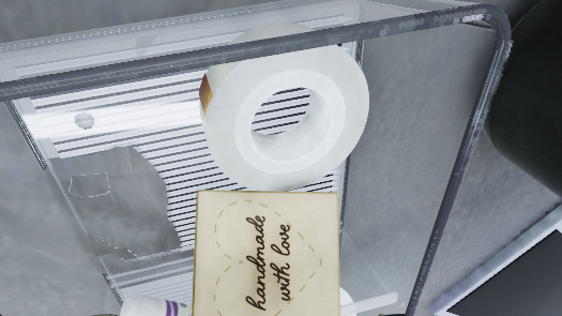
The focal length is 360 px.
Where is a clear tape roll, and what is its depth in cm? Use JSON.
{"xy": [333, 126], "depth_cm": 11.6}
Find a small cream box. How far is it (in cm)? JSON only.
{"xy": [270, 290], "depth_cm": 12.1}
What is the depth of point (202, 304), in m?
0.120
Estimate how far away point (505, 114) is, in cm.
12.7
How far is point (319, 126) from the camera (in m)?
0.121
